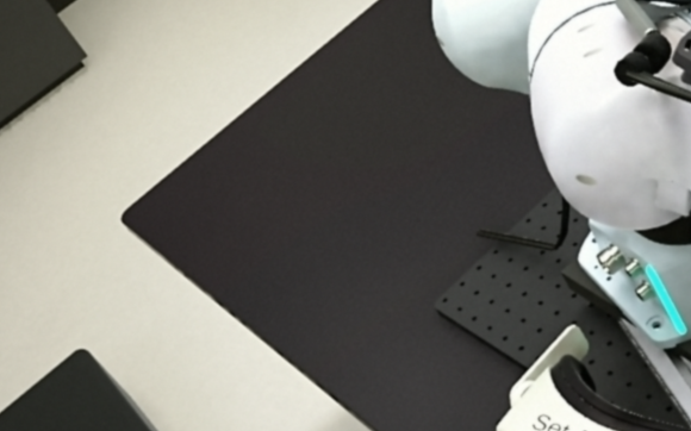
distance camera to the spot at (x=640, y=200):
2.1 ft
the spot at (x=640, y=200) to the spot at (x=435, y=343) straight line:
2.2 ft
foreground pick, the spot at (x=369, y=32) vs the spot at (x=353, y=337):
the spot at (x=353, y=337)
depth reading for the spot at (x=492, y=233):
4.4 ft
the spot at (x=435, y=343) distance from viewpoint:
4.3 ft
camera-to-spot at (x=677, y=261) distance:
3.3 ft
